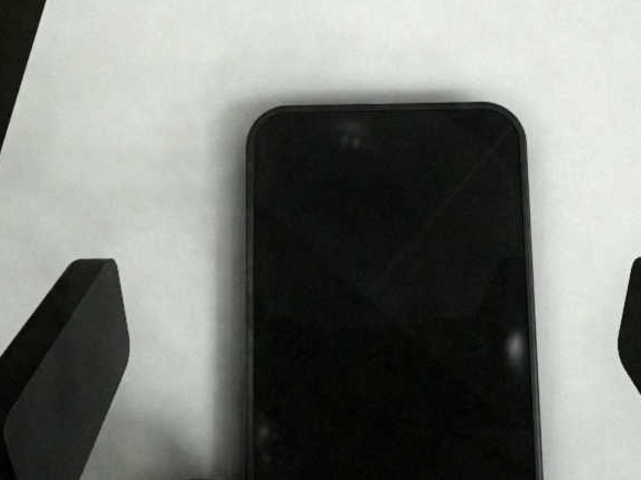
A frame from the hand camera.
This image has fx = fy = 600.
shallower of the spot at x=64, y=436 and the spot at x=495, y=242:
The spot at x=64, y=436.
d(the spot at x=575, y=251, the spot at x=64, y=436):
12.0 centimeters.
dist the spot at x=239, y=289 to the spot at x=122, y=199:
3.8 centimeters.
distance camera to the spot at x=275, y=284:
14.1 centimeters.
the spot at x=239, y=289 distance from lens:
15.1 centimeters.
